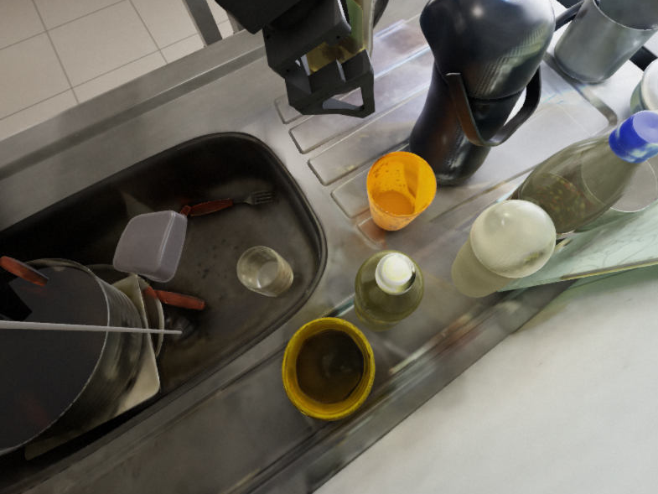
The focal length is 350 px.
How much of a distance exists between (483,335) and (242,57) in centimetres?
58.3

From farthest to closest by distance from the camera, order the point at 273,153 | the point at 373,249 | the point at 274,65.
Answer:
the point at 273,153 → the point at 373,249 → the point at 274,65

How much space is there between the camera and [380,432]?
1.246ft

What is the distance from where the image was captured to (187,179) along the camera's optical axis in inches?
25.36

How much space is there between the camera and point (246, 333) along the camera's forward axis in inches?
24.61

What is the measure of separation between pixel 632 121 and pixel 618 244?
0.122 m

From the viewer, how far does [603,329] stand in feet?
0.743

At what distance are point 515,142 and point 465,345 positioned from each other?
0.335 m

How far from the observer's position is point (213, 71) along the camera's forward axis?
0.594m

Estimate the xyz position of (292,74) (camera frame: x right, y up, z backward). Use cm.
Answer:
(-2.5, 13.5, -25.5)

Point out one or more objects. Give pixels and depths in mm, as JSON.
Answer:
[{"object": "orange cup", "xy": [391, 183], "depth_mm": 481}, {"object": "dark blue thermos", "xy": [474, 30], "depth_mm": 277}, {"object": "plastic container", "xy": [152, 256], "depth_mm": 623}, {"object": "grey metal container", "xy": [624, 2], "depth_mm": 474}]

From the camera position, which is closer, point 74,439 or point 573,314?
point 573,314

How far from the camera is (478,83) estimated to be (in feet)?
1.018

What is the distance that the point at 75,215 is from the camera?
1.939 feet

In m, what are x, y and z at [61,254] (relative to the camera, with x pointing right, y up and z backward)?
(-0.453, -0.002, -0.646)

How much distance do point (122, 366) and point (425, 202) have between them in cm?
48.2

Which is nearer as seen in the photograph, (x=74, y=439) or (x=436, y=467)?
(x=436, y=467)

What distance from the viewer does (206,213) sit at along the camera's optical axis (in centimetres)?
68.9
